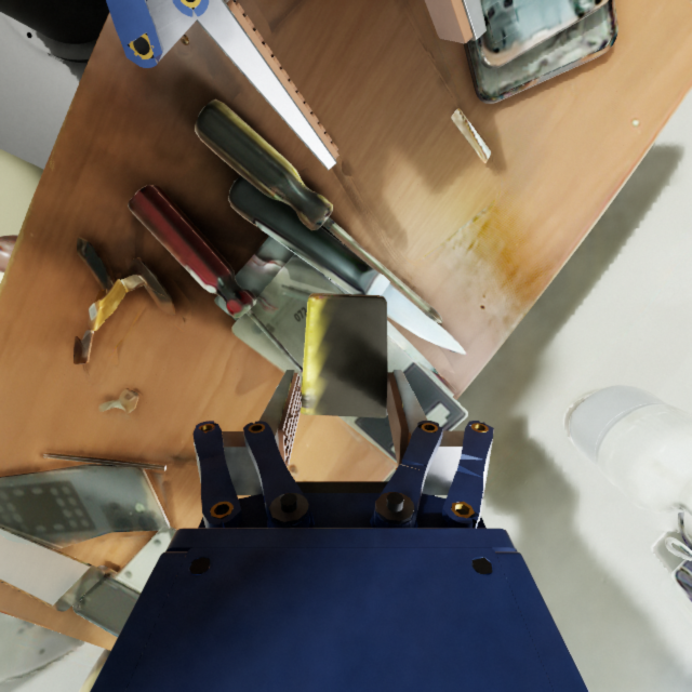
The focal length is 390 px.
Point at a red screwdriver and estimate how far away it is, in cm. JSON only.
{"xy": [207, 263], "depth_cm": 21.0}
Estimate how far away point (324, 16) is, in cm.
18.8
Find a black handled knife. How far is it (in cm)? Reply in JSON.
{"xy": [346, 261], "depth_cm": 21.6}
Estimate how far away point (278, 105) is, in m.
0.126
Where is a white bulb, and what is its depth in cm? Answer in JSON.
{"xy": [642, 441], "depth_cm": 25.9}
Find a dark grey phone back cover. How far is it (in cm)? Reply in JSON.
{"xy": [72, 495], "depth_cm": 28.6}
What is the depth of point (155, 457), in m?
0.279
